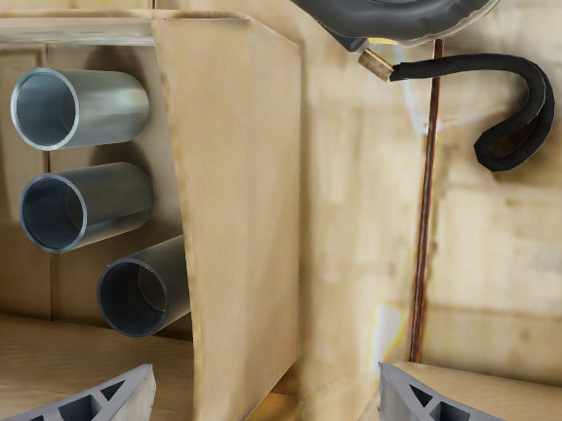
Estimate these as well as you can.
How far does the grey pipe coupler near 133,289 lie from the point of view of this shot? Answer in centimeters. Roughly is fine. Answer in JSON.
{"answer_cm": 28}
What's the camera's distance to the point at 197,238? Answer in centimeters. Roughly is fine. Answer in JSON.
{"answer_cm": 18}
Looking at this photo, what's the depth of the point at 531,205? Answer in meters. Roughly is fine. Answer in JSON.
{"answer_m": 0.26}
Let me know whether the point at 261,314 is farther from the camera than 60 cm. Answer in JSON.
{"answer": false}
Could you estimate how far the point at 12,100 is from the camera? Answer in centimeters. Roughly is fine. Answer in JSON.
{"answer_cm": 26}
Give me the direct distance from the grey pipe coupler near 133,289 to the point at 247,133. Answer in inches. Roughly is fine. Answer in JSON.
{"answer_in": 4}
